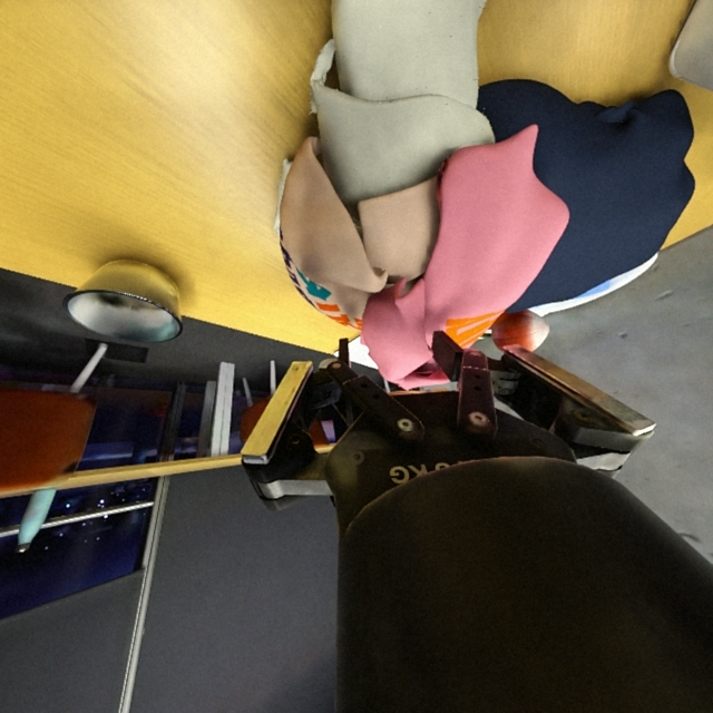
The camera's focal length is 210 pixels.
For the fingertips to be even with the steel cup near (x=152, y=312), the arm must advance 3.9 inches.
To bring the tool in line with the steel cup, nudge it left.
